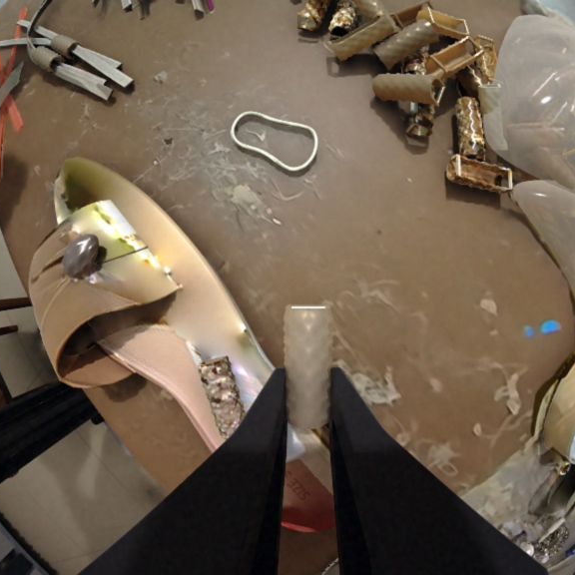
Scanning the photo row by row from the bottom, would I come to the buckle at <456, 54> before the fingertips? No.
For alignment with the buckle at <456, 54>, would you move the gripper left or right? right
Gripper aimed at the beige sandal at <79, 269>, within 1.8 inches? No.
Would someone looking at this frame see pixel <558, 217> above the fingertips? Yes.
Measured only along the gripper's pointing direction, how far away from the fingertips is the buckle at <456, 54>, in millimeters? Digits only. 102
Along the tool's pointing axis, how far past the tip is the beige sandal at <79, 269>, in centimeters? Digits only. 2.7
